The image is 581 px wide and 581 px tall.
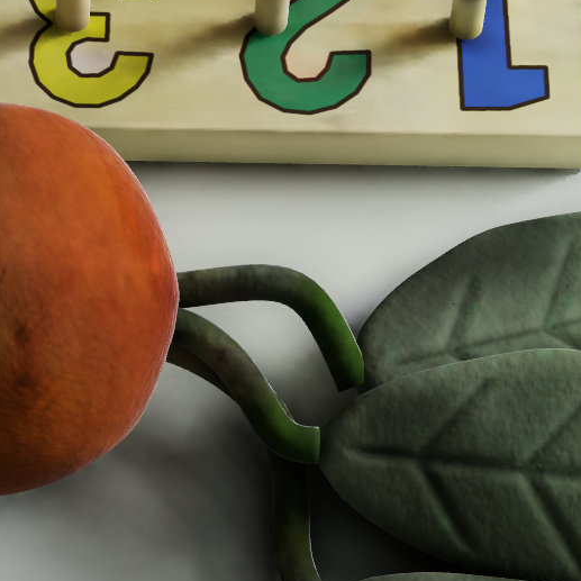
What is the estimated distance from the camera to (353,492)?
100.6cm

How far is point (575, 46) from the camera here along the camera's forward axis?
1.064 metres

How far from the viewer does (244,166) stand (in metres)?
1.061

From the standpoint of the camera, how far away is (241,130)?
105.0 centimetres

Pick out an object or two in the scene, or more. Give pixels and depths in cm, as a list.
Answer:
- plush toy (0, 265): 96.3 cm

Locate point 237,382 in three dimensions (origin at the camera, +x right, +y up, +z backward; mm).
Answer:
(-10, -18, -1007)

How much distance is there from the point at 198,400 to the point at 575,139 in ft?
0.313

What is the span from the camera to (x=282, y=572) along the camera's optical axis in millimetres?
1005

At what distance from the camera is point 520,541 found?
3.304 ft

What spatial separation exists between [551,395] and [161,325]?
0.079 m

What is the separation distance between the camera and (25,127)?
98.3 centimetres

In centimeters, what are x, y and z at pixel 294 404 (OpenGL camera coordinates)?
(0.1, -2.3, -103.3)

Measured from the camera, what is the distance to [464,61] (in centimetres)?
106.1
